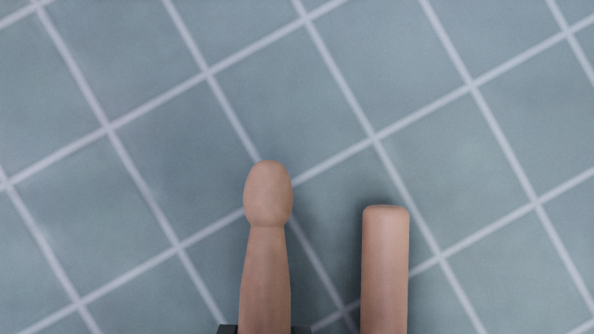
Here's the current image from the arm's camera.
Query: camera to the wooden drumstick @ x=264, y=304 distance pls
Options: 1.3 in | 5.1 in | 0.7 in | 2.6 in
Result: 5.1 in
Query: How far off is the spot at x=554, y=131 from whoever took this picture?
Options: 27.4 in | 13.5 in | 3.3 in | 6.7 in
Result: 6.7 in
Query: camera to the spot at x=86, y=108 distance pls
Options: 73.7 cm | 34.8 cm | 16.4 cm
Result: 16.4 cm
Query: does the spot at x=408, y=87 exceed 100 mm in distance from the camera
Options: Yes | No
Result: Yes
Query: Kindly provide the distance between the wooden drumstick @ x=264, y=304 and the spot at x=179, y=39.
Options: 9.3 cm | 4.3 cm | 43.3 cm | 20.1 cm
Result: 9.3 cm
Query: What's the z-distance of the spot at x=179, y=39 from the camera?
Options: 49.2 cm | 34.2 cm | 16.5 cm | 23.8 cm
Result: 16.5 cm
